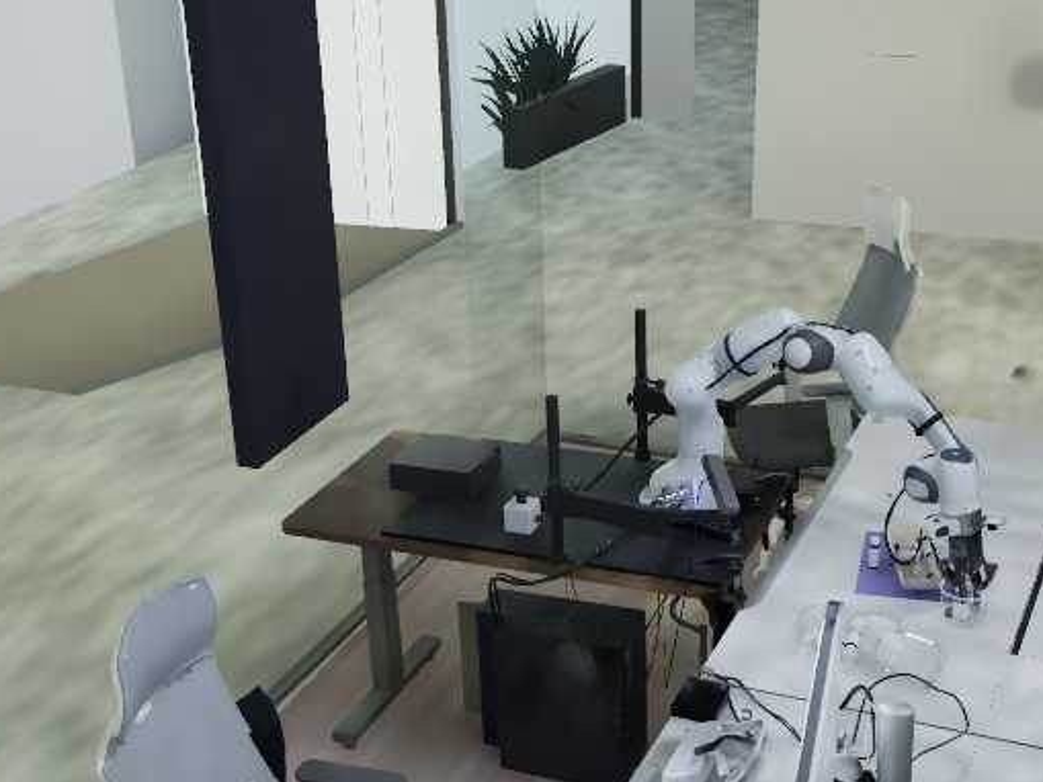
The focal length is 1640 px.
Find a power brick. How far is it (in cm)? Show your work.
Location: (710, 699)
Edges: (676, 695), (724, 707)
Apparent size = √((724 − 676)² + (707 − 695)²) = 49 px
True size ≈ 10.5 cm
Distance = focal length × true size ÷ apparent size = 1640 × 10.5 ÷ 49 = 351.4 cm
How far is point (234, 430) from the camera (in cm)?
441.9
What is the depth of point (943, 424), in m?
3.697
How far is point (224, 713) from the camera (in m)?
3.281
